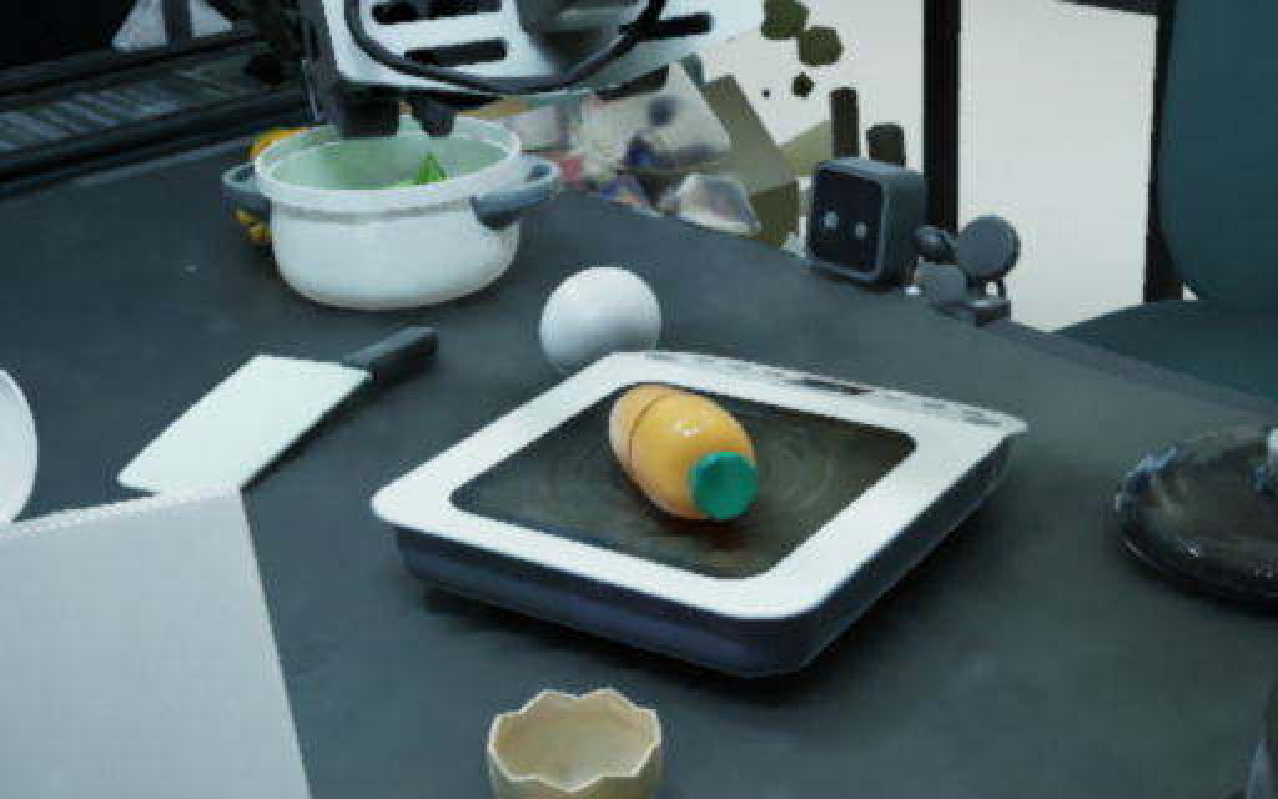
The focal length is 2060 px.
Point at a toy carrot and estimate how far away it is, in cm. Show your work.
Position in the image: (692, 430)
Edge pixels: (693, 394), (693, 518)
Size in the image = 518 - 394 = 124 px
Physical size ~ 3.7 cm
Depth = focal length * physical size / size in the image = 2060 * 3.7 / 124 = 61.5 cm
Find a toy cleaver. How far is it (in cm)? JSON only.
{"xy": [265, 395], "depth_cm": 78.2}
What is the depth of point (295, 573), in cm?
66.8
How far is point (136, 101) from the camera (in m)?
1.243
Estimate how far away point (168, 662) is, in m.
0.403
